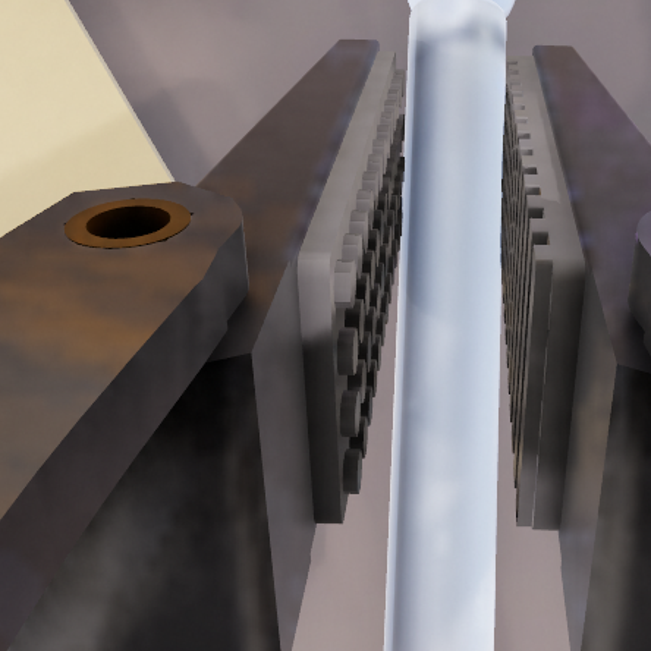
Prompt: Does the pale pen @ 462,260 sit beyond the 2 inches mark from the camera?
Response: yes

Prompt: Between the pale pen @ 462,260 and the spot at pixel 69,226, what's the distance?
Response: 2.3 inches

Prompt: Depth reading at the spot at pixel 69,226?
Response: 1.8 inches

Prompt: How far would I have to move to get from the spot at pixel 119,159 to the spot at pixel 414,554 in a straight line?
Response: 3.2 inches

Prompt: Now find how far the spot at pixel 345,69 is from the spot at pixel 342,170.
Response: 1.0 inches

